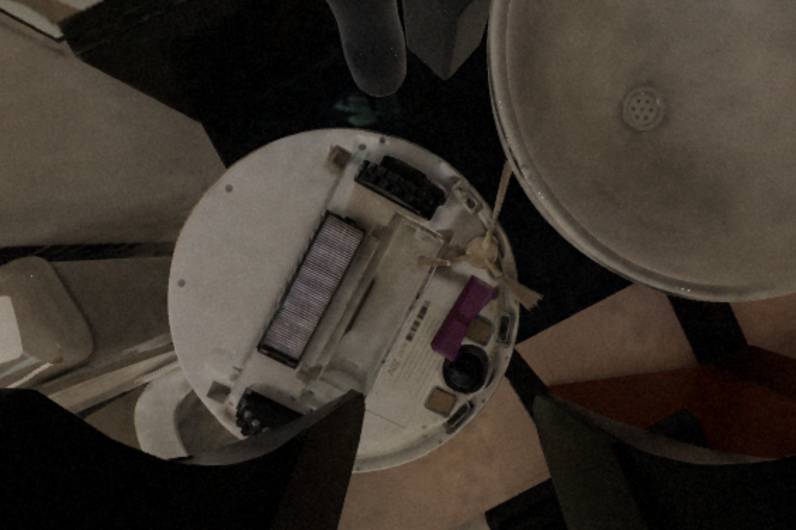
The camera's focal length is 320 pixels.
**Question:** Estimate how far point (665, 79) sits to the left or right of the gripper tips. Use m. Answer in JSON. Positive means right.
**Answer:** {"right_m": 0.266}

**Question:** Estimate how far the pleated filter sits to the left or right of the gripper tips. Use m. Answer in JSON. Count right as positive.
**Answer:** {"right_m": -0.128}

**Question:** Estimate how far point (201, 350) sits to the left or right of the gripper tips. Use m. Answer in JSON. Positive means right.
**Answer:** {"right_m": -0.240}

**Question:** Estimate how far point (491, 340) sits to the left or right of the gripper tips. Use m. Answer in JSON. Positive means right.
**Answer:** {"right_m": 0.051}

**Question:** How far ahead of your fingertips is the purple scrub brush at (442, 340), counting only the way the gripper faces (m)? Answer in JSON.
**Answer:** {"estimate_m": 0.124}

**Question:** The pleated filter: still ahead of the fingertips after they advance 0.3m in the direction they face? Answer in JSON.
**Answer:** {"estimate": false}

